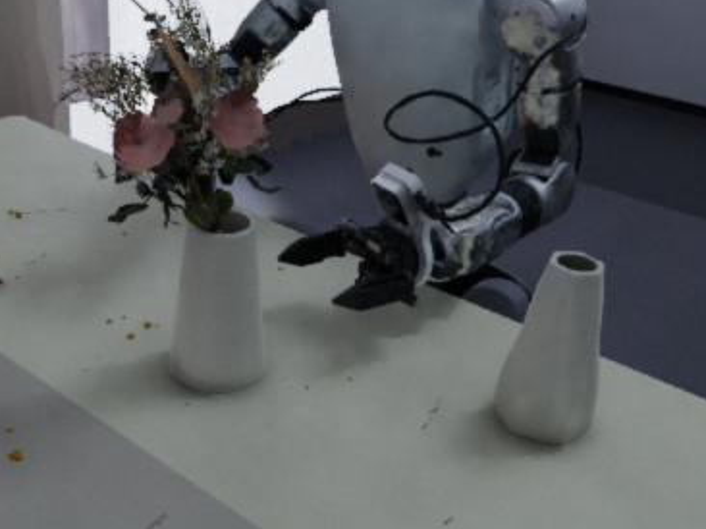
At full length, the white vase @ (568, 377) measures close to 15.2 centimetres.
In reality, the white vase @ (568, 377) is 6.4 centimetres wide.
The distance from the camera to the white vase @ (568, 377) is 67.6 centimetres.
